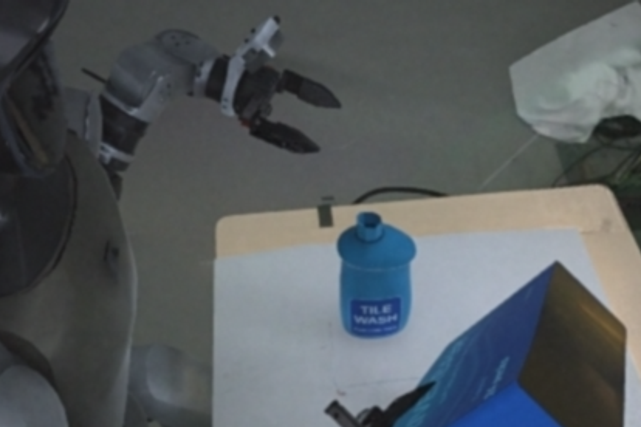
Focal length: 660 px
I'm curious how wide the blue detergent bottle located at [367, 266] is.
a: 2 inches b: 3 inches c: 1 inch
b
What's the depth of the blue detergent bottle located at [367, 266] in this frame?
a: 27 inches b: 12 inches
a
